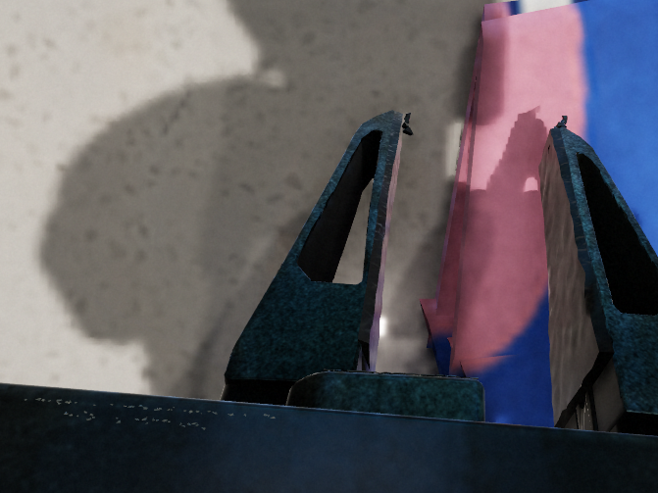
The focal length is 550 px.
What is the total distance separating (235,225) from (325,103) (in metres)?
0.04

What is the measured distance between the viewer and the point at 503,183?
13.3 cm

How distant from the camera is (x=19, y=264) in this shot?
0.510 ft

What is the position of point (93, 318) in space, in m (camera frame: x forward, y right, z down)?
(0.156, -0.060, 0.019)

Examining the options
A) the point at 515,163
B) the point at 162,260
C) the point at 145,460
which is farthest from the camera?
the point at 162,260

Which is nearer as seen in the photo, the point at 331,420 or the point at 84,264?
the point at 331,420

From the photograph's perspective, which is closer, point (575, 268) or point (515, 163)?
point (575, 268)

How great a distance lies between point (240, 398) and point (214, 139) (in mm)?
96

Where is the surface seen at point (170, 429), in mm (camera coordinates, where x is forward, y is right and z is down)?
(51, -13, 16)

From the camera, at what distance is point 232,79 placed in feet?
0.48

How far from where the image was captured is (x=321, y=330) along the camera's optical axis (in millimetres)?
71

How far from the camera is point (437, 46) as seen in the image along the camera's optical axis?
0.468ft

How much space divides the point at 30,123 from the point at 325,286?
0.11m

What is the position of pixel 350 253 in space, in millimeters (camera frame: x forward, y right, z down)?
(149, 7, 2)

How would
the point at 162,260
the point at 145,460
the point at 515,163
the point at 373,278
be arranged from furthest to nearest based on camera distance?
the point at 162,260 > the point at 515,163 > the point at 373,278 > the point at 145,460

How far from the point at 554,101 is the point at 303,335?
9.5 centimetres

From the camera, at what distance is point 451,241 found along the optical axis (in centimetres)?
14.2

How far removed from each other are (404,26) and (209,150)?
0.06m

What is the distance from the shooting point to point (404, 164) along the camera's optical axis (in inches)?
5.76

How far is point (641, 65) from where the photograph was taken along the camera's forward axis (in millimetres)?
121

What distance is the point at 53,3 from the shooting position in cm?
14.8

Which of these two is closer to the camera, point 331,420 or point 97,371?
point 331,420
